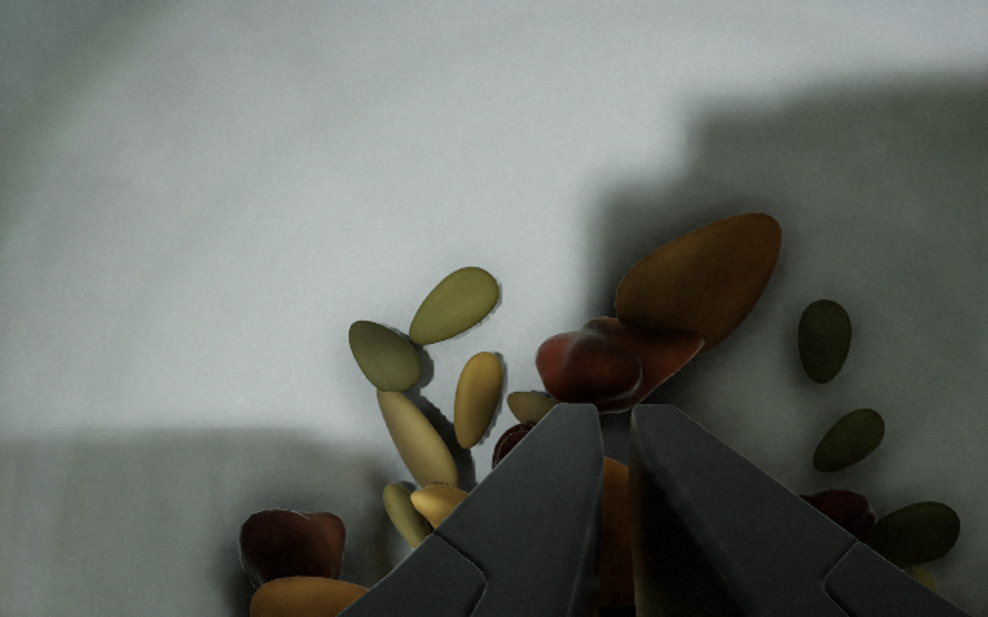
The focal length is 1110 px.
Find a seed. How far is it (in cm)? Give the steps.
Pixel: (416, 445)
Endpoints: (370, 320), (446, 485)
Apparent span = √((446 - 370)² + (485 - 320)²) = 182 px
True span ≈ 2.1 cm
Depth = focal length × true span / apparent span = 1110 × 2.1 / 182 = 12.8 cm
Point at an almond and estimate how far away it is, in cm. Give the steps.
Pixel: (710, 276)
Endpoints: (653, 328), (767, 214)
Apparent span = √((767 - 653)² + (328 - 214)²) = 161 px
True span ≈ 1.8 cm
Depth = focal length × true span / apparent span = 1110 × 1.8 / 161 = 12.4 cm
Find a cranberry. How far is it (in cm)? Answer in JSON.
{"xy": [581, 374], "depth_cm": 11.8}
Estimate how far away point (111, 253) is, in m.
0.117
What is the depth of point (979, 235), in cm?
12.4
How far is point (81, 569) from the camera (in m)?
0.119
